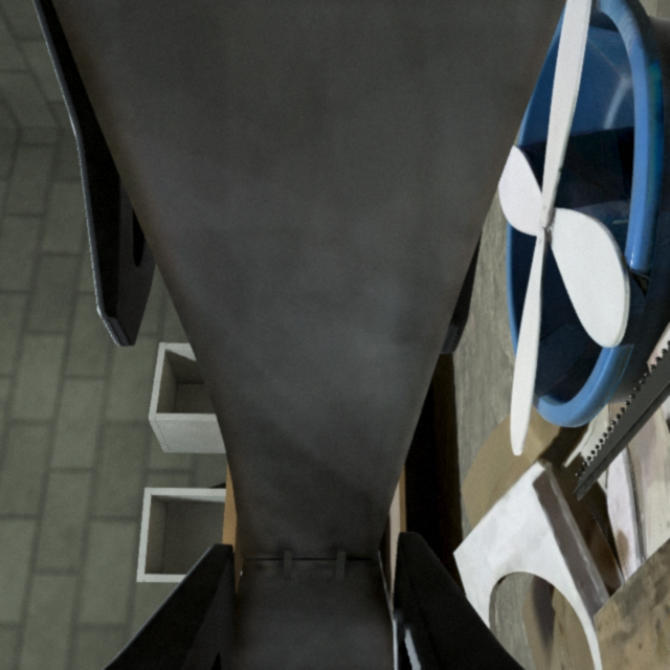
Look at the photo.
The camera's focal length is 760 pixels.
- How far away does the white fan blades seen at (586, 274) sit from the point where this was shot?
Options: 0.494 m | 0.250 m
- 0.494 m
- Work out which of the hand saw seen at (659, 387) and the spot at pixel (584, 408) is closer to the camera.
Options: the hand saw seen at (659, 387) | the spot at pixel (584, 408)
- the hand saw seen at (659, 387)
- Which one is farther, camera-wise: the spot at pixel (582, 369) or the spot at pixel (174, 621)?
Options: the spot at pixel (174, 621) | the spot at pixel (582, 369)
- the spot at pixel (582, 369)
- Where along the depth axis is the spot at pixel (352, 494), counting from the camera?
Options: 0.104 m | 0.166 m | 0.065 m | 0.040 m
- 0.104 m
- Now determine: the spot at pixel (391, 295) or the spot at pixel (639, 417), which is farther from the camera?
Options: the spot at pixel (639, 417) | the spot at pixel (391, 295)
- the spot at pixel (639, 417)
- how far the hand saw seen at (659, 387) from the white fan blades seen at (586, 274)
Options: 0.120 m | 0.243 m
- 0.243 m
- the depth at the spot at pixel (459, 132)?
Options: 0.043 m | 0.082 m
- 0.082 m
